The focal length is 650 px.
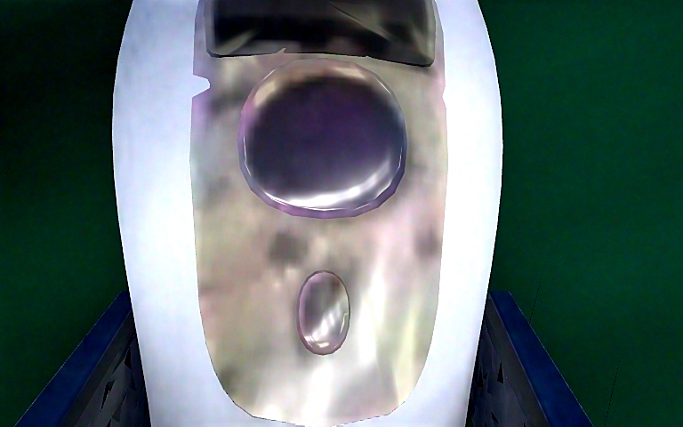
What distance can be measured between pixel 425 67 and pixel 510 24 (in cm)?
8.5

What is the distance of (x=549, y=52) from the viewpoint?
0.174 metres

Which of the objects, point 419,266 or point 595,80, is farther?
point 595,80

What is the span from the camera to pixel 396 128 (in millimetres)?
97

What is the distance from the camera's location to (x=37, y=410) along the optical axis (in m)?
0.087

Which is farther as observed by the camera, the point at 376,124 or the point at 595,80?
the point at 595,80

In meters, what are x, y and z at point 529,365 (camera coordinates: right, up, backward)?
(0.028, -0.023, -0.097)

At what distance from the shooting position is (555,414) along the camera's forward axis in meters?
0.087

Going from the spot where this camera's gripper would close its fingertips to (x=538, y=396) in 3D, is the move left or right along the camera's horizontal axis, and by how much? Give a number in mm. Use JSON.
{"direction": "right", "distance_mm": 32}

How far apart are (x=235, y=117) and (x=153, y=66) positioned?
1.8cm

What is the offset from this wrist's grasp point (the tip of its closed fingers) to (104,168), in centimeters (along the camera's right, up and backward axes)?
(-5.5, 3.8, -4.0)

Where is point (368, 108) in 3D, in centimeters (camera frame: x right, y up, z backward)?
(0.4, 1.5, -9.6)

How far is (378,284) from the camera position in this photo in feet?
0.309

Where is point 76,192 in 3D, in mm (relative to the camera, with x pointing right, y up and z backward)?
(-66, 5, -163)

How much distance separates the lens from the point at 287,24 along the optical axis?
3.89 inches

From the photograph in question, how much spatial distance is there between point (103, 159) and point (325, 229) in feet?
0.306

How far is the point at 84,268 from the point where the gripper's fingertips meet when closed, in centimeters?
6.8

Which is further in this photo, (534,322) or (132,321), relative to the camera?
(534,322)

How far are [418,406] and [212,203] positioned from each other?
0.042 metres

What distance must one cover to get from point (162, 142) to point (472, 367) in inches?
2.37

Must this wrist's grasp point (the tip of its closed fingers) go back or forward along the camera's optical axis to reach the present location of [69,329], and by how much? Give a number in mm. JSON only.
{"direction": "forward", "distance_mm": 30}

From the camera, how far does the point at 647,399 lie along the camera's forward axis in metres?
0.151

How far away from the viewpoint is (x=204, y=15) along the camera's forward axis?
3.96 inches

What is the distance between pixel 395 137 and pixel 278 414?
4.3 cm

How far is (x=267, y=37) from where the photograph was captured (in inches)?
3.86
